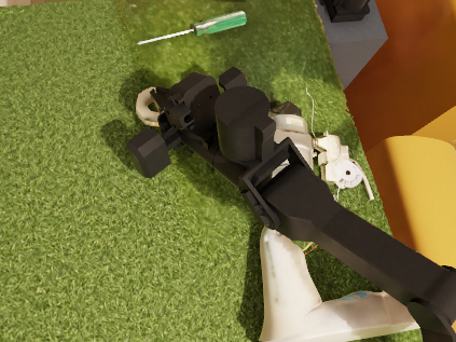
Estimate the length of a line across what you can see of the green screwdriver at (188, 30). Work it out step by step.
Actual size ≈ 18.4 cm
Edges: (137, 44), (245, 16)
Size in pixels = √((245 - 137)² + (44 - 16)²) = 112 px
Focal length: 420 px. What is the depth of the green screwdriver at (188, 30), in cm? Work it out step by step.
Distance from the camera = focal length × actual size / size in pixels = 420 × 18.4 / 112 = 69.0 cm
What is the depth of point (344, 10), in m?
0.727
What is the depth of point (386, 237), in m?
0.407
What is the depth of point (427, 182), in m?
0.746
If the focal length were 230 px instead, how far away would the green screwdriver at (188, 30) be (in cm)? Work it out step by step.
Distance from the camera = focal length × actual size / size in pixels = 230 × 18.4 / 112 = 37.8 cm
